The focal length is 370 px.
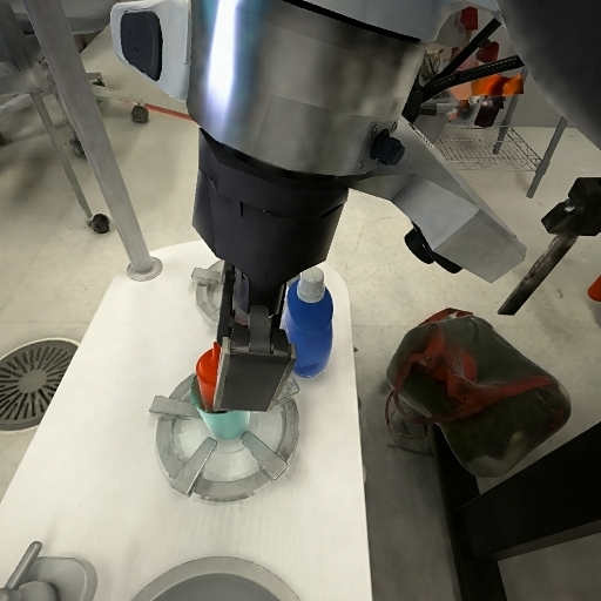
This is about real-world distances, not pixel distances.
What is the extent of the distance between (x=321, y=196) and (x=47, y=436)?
0.35m

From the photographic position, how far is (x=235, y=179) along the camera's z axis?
147 mm

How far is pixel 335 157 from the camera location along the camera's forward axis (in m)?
0.13

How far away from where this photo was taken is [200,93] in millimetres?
131

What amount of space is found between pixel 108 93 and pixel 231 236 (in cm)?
187.1

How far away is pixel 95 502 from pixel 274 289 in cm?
26.5

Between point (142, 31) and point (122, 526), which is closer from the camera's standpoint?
point (142, 31)

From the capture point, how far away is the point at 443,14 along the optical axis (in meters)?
0.12

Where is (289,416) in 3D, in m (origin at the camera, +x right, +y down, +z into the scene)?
(-0.011, 0.110, 0.351)

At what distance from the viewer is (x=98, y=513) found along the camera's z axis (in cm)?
30.2

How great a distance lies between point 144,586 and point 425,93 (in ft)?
1.32

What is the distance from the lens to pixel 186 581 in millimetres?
274

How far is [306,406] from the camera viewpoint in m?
0.37

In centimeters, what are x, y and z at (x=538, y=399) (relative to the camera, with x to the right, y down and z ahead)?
(44.2, 18.5, 68.9)

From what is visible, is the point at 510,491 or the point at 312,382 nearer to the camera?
the point at 312,382

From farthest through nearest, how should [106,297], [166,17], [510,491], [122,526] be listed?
1. [510,491]
2. [106,297]
3. [122,526]
4. [166,17]

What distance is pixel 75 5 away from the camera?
1325 millimetres
